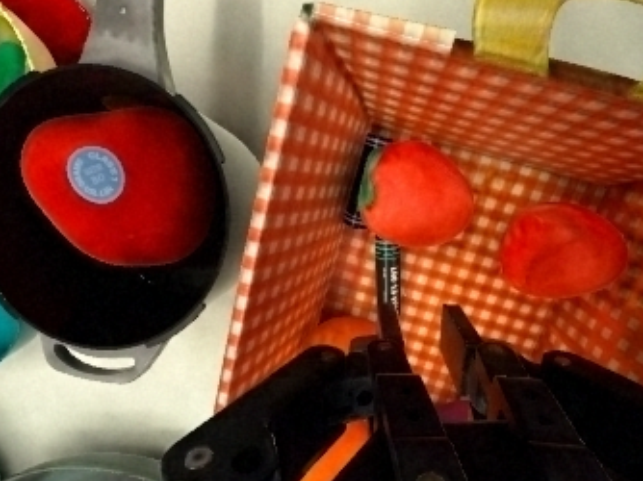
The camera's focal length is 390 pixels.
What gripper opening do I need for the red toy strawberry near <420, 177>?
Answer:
Approx. 5.0 cm
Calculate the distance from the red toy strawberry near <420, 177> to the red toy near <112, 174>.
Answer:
Approx. 12.9 cm
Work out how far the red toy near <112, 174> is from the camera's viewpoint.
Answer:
Approx. 16.1 cm
